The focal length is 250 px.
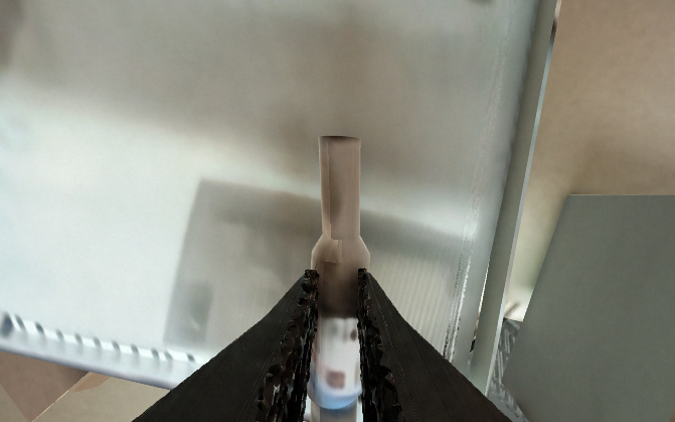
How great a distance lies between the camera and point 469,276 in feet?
0.464

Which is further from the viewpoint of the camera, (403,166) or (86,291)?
(86,291)

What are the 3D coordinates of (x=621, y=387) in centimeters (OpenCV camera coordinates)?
(22.8, 14.1, 19.8)

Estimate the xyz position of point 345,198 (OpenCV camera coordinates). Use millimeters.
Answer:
(4, -5, 96)

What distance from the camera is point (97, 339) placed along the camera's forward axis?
16.5 cm

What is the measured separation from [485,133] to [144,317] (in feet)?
0.746

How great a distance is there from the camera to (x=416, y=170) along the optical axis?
0.140 metres

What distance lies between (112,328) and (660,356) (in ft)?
1.237

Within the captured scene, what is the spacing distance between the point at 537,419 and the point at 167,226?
0.388 m

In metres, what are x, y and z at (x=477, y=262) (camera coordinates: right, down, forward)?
(0.080, 0.029, 0.140)

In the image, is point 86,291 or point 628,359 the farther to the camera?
point 628,359

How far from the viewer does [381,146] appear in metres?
0.141

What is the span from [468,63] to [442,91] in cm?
2.0

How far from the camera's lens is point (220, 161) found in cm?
15.1

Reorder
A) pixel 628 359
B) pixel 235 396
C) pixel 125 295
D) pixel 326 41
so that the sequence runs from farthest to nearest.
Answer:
pixel 628 359 → pixel 125 295 → pixel 326 41 → pixel 235 396

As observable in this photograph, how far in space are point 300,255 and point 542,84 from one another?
15.2cm

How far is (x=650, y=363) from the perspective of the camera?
0.184 metres

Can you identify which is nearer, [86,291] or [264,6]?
[264,6]

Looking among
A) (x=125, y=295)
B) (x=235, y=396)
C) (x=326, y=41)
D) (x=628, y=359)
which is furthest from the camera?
(x=628, y=359)

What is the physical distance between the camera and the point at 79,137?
158mm

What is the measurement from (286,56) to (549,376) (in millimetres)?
381

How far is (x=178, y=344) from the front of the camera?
0.160 meters

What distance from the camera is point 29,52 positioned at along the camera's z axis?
6.19 inches
